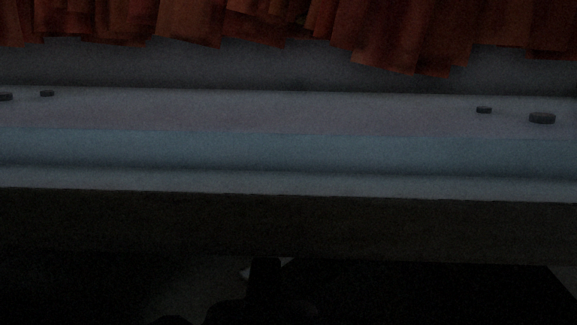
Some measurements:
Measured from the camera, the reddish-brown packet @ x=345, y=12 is 0.203 m away.
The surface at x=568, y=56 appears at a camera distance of 0.215 m.
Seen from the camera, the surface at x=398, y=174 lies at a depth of 0.159 m.
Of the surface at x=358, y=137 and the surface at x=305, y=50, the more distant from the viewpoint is the surface at x=305, y=50.
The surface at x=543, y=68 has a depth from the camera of 0.247 m.
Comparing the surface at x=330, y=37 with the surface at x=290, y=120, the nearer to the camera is the surface at x=290, y=120.
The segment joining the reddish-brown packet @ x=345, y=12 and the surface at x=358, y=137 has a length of 0.072 m.
